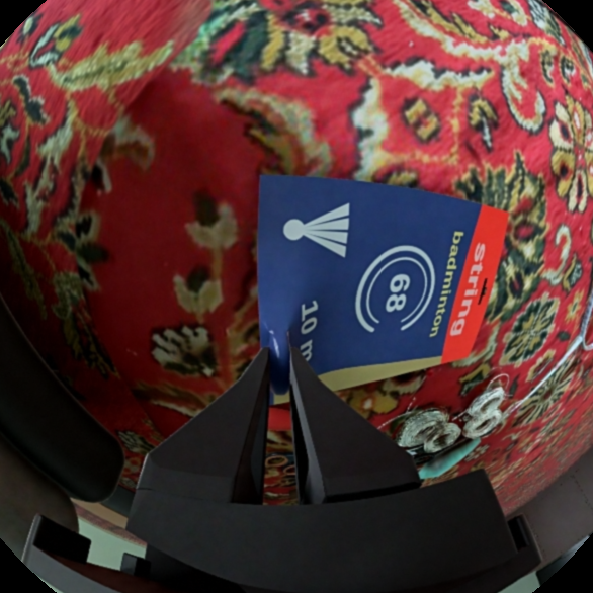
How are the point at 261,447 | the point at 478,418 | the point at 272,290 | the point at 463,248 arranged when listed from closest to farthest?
the point at 261,447 → the point at 272,290 → the point at 463,248 → the point at 478,418

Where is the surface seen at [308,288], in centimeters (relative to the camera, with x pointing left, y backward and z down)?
(-0.5, -12.2, -0.4)

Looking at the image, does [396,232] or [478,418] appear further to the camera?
[478,418]

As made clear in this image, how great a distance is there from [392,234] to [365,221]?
1.8 centimetres

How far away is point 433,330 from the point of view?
0.549 feet

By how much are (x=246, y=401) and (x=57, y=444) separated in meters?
0.17

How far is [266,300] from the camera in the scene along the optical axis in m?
0.12

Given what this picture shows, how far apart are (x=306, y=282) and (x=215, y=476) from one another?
94 mm

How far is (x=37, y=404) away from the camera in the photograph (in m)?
0.10

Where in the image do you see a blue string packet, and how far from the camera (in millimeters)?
(406, 299), 149 millimeters

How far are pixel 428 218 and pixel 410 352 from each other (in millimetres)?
93

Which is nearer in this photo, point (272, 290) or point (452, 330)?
point (272, 290)

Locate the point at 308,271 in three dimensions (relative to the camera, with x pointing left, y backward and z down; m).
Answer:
(-0.005, -0.121, -0.011)

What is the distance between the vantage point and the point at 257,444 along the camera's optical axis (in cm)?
8.7

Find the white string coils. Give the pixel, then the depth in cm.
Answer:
(486,411), 21.8 cm

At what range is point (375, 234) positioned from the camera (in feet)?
0.41

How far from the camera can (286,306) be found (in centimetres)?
11.7

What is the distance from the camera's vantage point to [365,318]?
0.15m

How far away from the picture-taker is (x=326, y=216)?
116 mm
